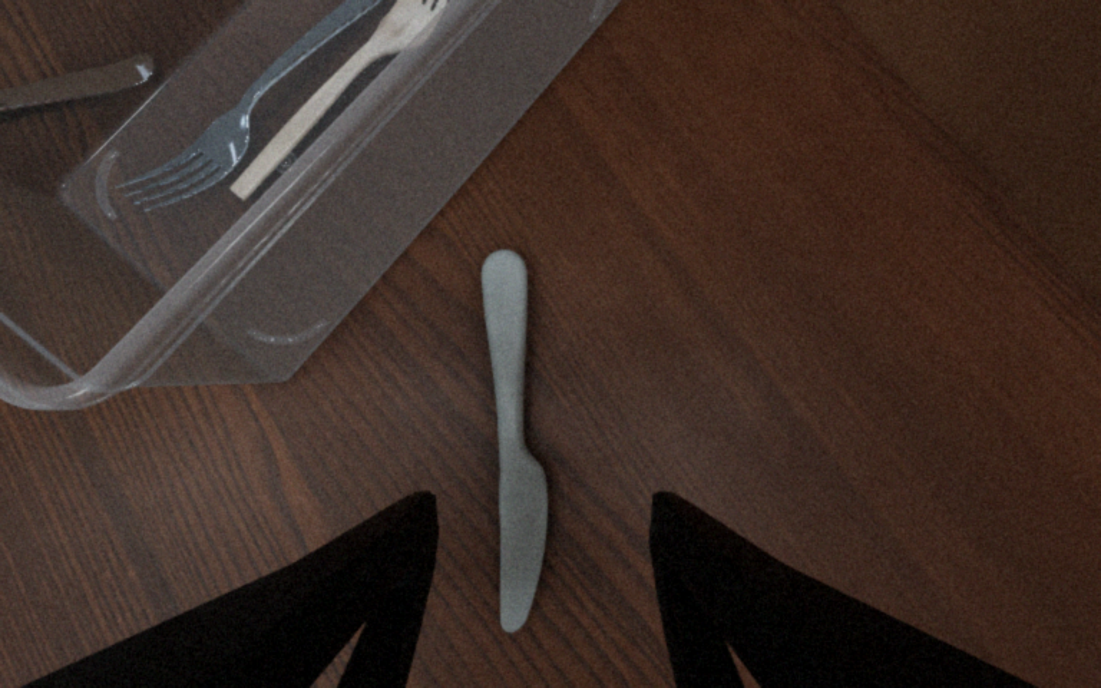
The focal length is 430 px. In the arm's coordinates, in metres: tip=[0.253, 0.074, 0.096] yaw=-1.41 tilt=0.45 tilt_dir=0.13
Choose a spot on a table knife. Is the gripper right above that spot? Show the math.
Table knife: at (518, 585)
Going straight down, the gripper lands at: (542, 458)
Offset right in the picture: about -0.011 m
Offset up in the picture: about -0.054 m
Picture right, in the arm's axes = (cos(yaw), sin(yaw)) = (cos(-1.41), sin(-1.41)) = (0.160, -0.987)
Picture up, in the arm's axes = (-sin(yaw), cos(yaw)) = (0.987, 0.160)
Move = offset right * picture right + offset up * picture up = -0.011 * (0.160, -0.987) + (-0.054) * (0.987, 0.160) = (-0.055, 0.002) m
Goal = tip + move = (0.253, 0.074) + (-0.055, 0.002) = (0.198, 0.076) m
Distance to move = sqrt((-0.055)^2 + 0.002^2) = 0.055 m
Lined up (within 0.02 m)? 0.055 >= 0.02, so no
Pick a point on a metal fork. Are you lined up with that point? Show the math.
Metal fork: at (234, 142)
Going straight down, the gripper lands at: (542, 458)
Offset right in the picture: about -0.157 m
Offset up in the picture: about 0.156 m
Picture right, in the arm's axes = (cos(yaw), sin(yaw)) = (cos(-1.41), sin(-1.41)) = (0.160, -0.987)
Picture up, in the arm's axes = (-sin(yaw), cos(yaw)) = (0.987, 0.160)
Move = offset right * picture right + offset up * picture up = -0.157 * (0.160, -0.987) + 0.156 * (0.987, 0.160) = (0.129, 0.180) m
Goal = tip + move = (0.253, 0.074) + (0.129, 0.180) = (0.382, 0.254) m
Distance to move = sqrt(0.129^2 + 0.180^2) = 0.221 m
Lined up (within 0.02 m)? 0.221 >= 0.02, so no
